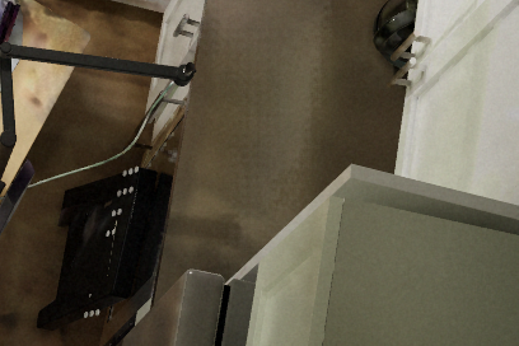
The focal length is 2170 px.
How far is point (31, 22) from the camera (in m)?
4.42
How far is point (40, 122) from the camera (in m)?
4.35
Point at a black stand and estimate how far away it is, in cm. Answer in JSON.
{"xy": [111, 220], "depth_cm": 481.0}
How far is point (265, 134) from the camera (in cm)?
435.6
